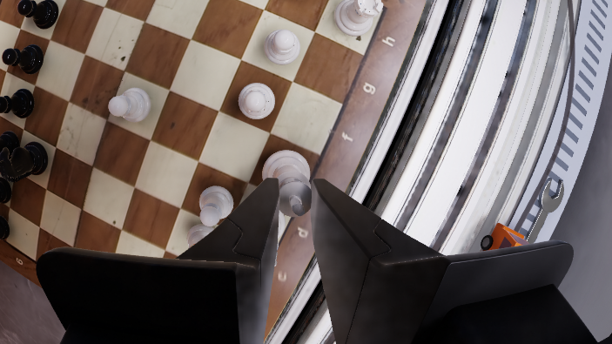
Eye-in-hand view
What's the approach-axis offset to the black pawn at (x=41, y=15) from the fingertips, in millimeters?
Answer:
53
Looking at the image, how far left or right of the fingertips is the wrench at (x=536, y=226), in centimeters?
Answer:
17.3 right
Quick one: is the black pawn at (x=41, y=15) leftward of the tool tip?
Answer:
yes
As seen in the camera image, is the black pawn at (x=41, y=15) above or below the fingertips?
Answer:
above
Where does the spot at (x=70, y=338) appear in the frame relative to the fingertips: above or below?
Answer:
below
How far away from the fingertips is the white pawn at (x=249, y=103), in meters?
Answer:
0.039
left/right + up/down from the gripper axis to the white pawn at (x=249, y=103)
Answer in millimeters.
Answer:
15 left and 23 up
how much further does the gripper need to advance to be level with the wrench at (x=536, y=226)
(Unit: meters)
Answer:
0.041
